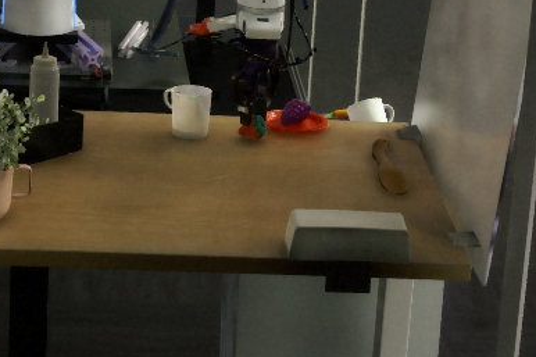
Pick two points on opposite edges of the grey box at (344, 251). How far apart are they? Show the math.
Actual span ≈ 19.0 cm
Endpoints: (287, 251), (410, 251)
Span in pixels = 410 − 287 = 123 px
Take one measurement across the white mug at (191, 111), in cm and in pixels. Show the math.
Actual span ≈ 6.9 cm
Endpoints: (172, 111), (209, 111)
Span in pixels = 209 − 172 = 37 px
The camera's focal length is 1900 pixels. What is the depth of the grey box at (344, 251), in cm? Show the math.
Distance from the camera = focal length × actual span / span in pixels = 1900 × 19.0 / 123 = 293.5 cm
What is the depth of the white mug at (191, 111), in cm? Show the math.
Distance from the camera = focal length × actual span / span in pixels = 1900 × 6.9 / 37 = 354.3 cm
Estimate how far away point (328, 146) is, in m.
3.48
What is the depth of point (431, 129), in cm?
346.8
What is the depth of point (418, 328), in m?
3.54
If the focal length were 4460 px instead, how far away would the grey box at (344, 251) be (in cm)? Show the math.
Distance from the camera = focal length × actual span / span in pixels = 4460 × 19.0 / 123 = 688.9 cm
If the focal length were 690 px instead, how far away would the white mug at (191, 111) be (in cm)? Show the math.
Distance from the camera = focal length × actual span / span in pixels = 690 × 6.9 / 37 = 128.7 cm
